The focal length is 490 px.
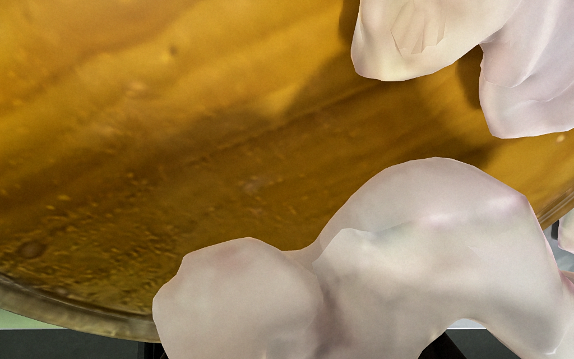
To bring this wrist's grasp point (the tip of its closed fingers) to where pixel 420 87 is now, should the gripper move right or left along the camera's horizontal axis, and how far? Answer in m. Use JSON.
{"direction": "right", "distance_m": 0.035}

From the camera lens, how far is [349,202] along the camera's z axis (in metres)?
0.094

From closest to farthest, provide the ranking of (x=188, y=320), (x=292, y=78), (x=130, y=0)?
(x=188, y=320)
(x=130, y=0)
(x=292, y=78)

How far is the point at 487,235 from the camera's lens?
8.2 cm

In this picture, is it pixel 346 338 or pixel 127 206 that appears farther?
pixel 127 206

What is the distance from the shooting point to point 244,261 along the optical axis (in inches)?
3.54

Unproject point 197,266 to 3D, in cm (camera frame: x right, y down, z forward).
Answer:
(-1.7, 1.6, 9.1)

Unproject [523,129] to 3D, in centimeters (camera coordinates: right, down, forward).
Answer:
(6.6, -1.4, 13.6)

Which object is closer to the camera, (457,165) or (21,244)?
(457,165)

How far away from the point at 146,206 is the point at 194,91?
0.042 m

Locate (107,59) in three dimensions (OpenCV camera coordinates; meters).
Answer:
(-0.046, -0.030, 0.123)

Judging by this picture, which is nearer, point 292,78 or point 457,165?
point 457,165

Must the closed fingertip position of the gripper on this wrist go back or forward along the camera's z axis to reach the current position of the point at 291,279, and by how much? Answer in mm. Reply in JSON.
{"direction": "back", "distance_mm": 33}

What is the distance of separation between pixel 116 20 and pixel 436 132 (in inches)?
4.01

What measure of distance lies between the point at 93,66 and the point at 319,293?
81mm

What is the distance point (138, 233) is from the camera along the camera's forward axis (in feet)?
0.518

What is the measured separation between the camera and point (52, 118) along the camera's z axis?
12.9 cm

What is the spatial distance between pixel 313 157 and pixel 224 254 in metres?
0.069

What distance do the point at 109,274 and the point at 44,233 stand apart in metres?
0.026

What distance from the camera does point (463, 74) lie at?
148 millimetres

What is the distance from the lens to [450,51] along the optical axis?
0.339 feet

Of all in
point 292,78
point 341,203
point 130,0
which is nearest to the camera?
point 130,0

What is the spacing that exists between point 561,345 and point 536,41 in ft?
0.214

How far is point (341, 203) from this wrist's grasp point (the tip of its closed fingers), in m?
0.057

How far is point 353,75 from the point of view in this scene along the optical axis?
0.140 metres

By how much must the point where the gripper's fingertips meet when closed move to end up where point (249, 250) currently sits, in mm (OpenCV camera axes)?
(-12, -24, -30)

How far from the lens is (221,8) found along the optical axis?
122mm
